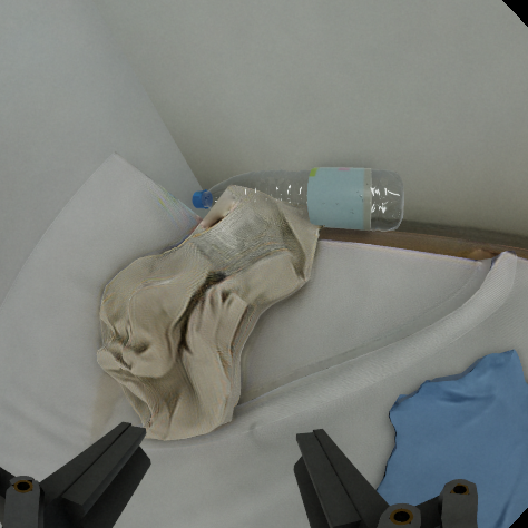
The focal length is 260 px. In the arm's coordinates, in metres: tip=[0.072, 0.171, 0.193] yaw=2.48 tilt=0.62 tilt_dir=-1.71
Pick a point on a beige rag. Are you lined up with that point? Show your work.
Beige rag: at (166, 342)
Spot straight below the gripper: (275, 440)
Gap right in the picture ≈ -0.078 m
Gap up in the picture ≈ 0.080 m
Picture right, in the arm's axes = (cos(yaw), sin(yaw)) = (cos(2.48), sin(2.48)) = (-0.789, 0.614)
Picture up, in the arm's axes = (-sin(yaw), cos(yaw)) = (-0.614, -0.789)
Move = gap right × picture right + gap up × picture up = -0.078 × (-0.789, 0.614) + 0.080 × (-0.614, -0.789) = (0.012, -0.111) m
New position = tip + move = (0.072, 0.171) + (0.012, -0.111) = (0.084, 0.060) m
Distance to move = √(0.012² + (-0.111)²) = 0.112 m
Lined up (within 0.02 m)? 0.112 ≥ 0.02, so no
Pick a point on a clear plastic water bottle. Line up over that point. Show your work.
Clear plastic water bottle: at (334, 188)
Spot straight below the gripper: (275, 440)
Gap right in the picture ≈ 0.098 m
Gap up in the picture ≈ 0.247 m
Picture right, in the arm's axes = (cos(yaw), sin(yaw)) = (cos(2.48), sin(2.48)) = (-0.789, 0.614)
Picture up, in the arm's axes = (-sin(yaw), cos(yaw)) = (-0.614, -0.789)
Move = gap right × picture right + gap up × picture up = 0.098 × (-0.789, 0.614) + 0.247 × (-0.614, -0.789) = (-0.229, -0.135) m
New position = tip + move = (0.072, 0.171) + (-0.229, -0.135) = (-0.157, 0.036) m
Distance to move = √((-0.229)² + (-0.135)²) = 0.266 m
Already lined up (within 0.02 m)? 0.266 ≥ 0.02, so no
